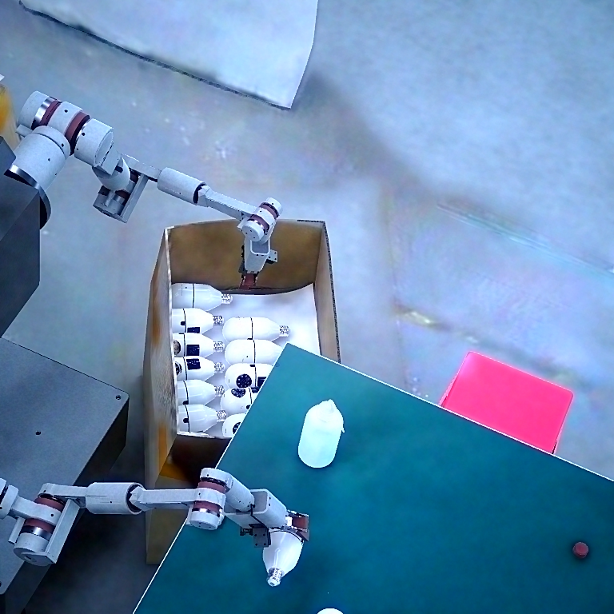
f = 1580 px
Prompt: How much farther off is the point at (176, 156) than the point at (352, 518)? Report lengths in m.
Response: 1.47m

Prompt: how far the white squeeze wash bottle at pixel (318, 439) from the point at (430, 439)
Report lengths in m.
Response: 0.28m

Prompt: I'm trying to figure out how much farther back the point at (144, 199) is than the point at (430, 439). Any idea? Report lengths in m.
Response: 1.21m

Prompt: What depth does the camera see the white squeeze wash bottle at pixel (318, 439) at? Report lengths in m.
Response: 2.98m

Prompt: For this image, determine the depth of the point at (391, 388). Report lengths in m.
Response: 3.21m

